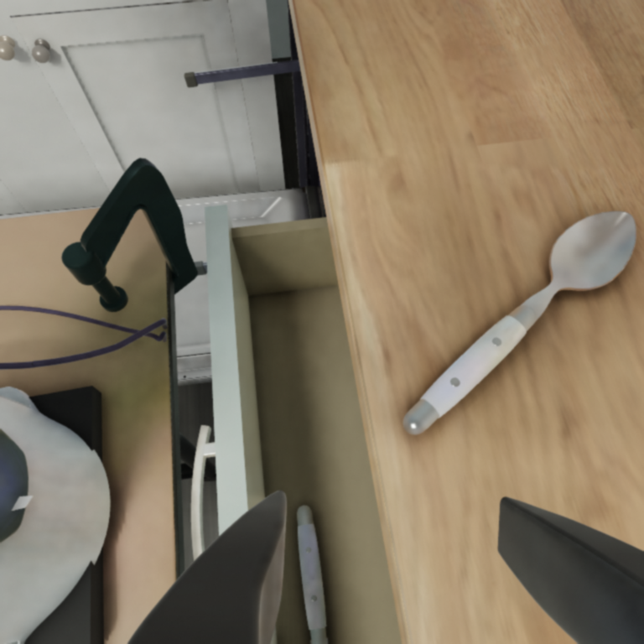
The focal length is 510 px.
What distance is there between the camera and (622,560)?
4.03 inches

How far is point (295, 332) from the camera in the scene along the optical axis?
48.1 cm

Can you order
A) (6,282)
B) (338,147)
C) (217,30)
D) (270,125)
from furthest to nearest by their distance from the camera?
(270,125), (217,30), (6,282), (338,147)

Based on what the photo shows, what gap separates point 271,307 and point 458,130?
244mm

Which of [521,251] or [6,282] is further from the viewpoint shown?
[6,282]

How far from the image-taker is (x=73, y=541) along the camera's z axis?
0.308 meters

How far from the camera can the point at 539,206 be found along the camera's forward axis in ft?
0.969

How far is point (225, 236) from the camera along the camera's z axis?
0.393 m

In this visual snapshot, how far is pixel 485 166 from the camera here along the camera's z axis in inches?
12.17

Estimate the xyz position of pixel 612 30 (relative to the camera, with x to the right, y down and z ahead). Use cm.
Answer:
(21.0, -21.0, 36.5)

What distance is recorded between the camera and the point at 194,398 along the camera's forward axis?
1.190m

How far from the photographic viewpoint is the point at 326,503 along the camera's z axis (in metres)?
0.413

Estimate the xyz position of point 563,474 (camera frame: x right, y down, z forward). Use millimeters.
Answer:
(109, 69, 229)

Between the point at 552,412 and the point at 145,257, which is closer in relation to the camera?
the point at 552,412

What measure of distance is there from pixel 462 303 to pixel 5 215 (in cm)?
116.4

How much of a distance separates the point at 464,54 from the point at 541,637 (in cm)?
34.9

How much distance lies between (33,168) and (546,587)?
121.2 centimetres

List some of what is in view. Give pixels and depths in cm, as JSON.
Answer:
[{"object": "spoon", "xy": [591, 249], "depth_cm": 27.7}]
